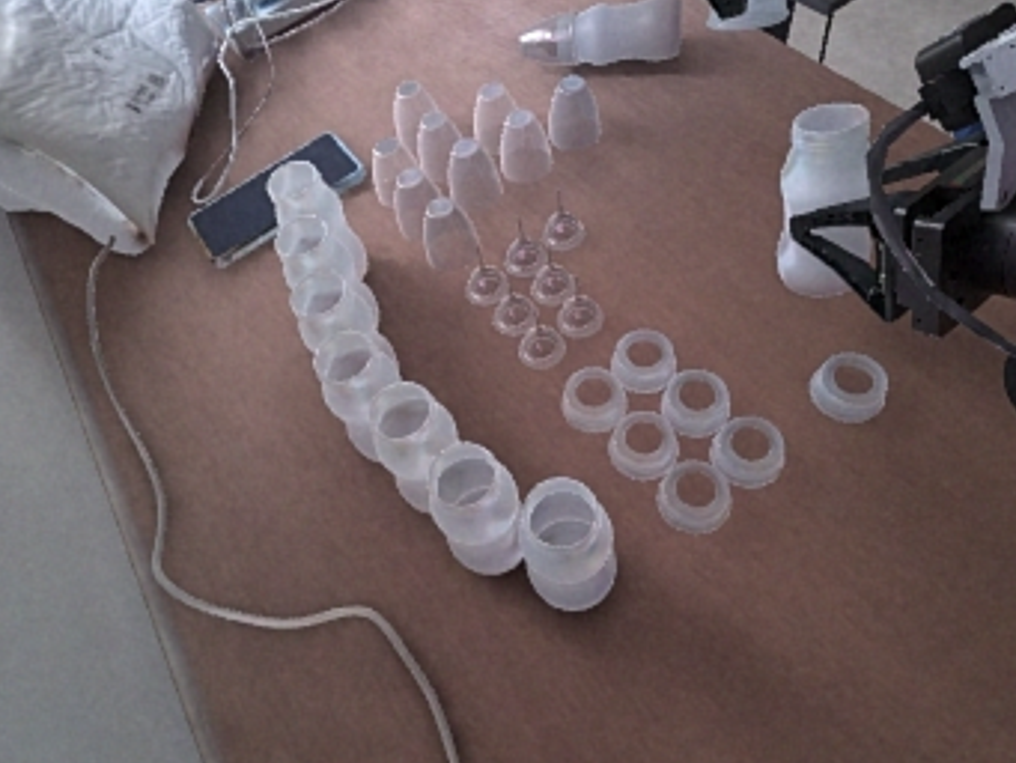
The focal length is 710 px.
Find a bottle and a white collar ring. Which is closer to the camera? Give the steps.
Bottle: at (627, 25), depth ≈ 61.9 cm
White collar ring: at (597, 415), depth ≈ 46.5 cm
Depths: 46.5 < 61.9
Closer: white collar ring
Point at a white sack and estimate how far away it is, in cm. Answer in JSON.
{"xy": [22, 111], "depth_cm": 58.7}
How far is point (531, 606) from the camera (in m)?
0.430
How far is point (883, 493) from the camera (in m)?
0.426
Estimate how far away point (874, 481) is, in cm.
43.0
